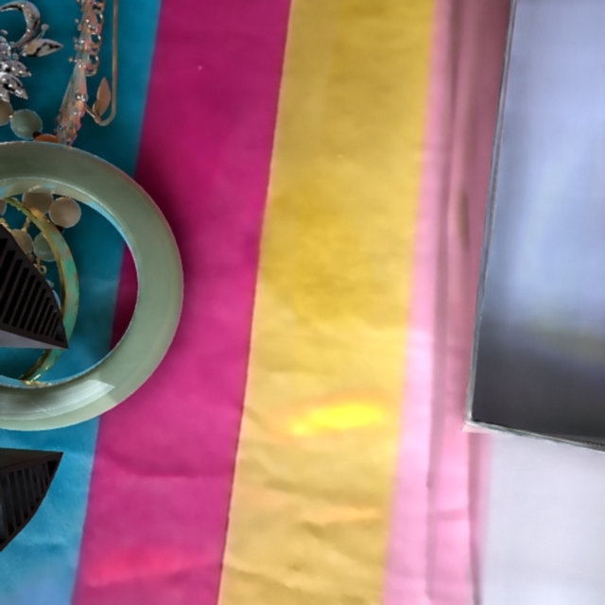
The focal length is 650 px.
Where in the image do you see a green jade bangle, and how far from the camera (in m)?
[102,390], 0.186 m

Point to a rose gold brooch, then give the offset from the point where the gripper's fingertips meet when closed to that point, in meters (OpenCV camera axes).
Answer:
(75, 95), offset (0.008, -0.089, 0.020)

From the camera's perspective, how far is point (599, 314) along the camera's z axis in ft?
0.61

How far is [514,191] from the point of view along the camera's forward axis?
195mm

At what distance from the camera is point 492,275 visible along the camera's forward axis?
7.56 inches

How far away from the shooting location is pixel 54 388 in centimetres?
18.1

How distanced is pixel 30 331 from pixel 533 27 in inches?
6.78

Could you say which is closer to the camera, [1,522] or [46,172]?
[1,522]

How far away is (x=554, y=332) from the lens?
18.8cm

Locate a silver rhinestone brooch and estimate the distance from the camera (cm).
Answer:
(7, 81), 20.9 cm

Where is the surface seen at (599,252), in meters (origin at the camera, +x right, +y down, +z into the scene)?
(0.087, -0.014, 0.189)

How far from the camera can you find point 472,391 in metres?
0.16

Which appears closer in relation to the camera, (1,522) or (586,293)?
(1,522)

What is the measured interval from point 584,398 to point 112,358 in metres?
0.13

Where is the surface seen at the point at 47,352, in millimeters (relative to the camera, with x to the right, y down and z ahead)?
(-76, 15, 195)

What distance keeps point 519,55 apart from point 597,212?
0.06 meters

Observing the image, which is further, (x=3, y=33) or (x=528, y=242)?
(x=3, y=33)

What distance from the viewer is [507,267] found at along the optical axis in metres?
0.19

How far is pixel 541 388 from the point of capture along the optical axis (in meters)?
0.19

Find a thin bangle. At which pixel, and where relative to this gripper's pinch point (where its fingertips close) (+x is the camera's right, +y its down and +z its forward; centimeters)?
[72,305], offset (0.6, -2.5, 2.3)

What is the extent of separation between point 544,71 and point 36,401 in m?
0.18
